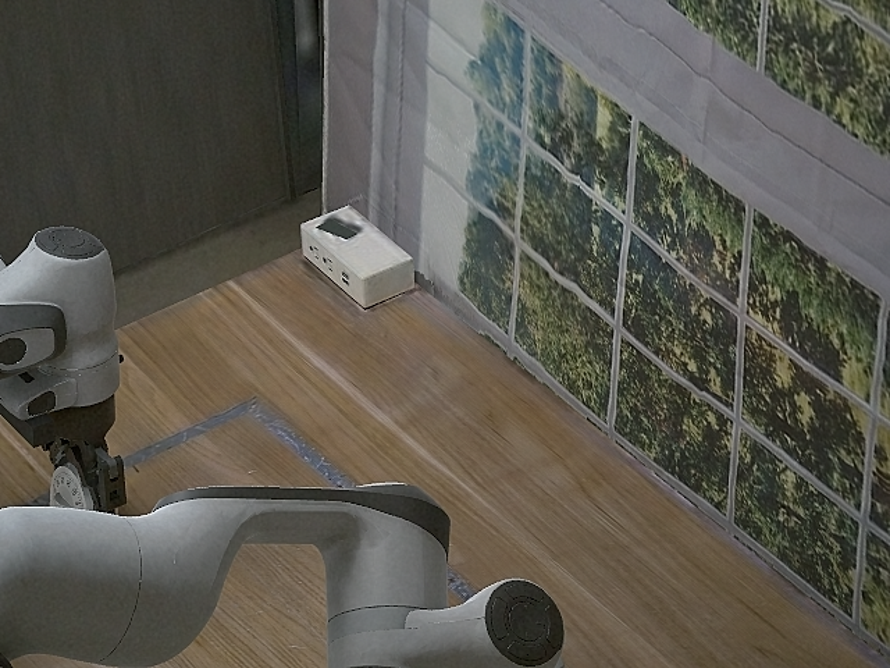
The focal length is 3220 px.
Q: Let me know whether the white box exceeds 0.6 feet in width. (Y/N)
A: N.
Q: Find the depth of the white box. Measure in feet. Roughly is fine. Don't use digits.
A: Twelve feet.
